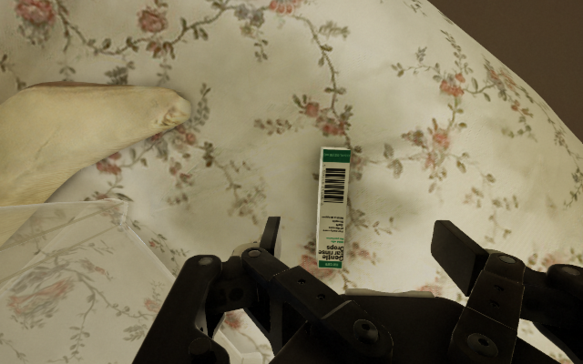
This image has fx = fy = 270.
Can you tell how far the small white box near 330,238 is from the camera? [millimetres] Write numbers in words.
two hundred twenty-seven millimetres
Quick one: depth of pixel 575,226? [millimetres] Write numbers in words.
two hundred fifty-five millimetres
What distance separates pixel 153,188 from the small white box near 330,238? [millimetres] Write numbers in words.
one hundred seventy-seven millimetres
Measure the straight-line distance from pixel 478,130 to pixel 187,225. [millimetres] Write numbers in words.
two hundred eighty-eight millimetres
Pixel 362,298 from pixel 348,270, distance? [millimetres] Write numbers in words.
one hundred ninety millimetres
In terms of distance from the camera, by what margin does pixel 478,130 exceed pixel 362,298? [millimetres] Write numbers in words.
one hundred fifty-four millimetres
